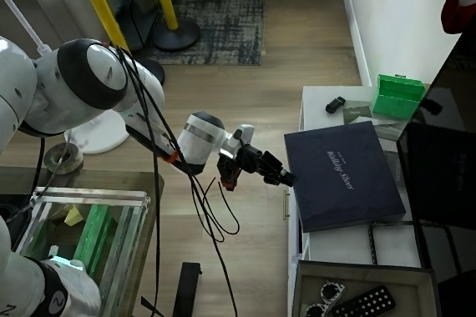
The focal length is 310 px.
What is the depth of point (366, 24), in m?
1.83
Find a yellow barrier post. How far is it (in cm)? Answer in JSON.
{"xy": [166, 40], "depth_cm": 204.6}
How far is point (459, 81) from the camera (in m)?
0.60
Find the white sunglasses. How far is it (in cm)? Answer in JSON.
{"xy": [333, 291], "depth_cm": 70.9}
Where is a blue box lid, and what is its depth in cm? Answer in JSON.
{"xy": [362, 180], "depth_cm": 83.8}
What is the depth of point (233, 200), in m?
1.53
